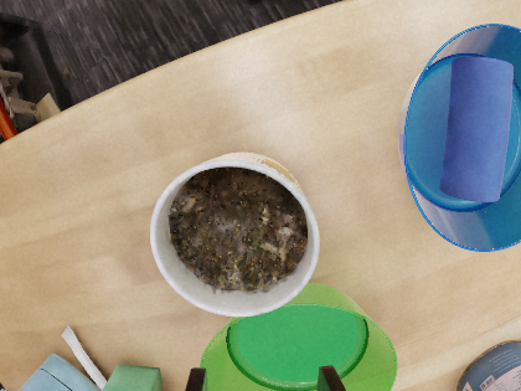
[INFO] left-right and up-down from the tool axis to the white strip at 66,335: left 6.1in; down 1.8in
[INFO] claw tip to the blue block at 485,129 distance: 6.5in
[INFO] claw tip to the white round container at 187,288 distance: 2.4in
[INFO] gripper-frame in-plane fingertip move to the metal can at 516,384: right 7.3in; down 2.3in
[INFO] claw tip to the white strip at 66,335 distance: 7.7in
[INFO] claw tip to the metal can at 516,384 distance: 7.8in
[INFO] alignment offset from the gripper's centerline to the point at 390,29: right 3.1in; up 7.1in
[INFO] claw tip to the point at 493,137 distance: 6.5in
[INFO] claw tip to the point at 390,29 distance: 7.9in
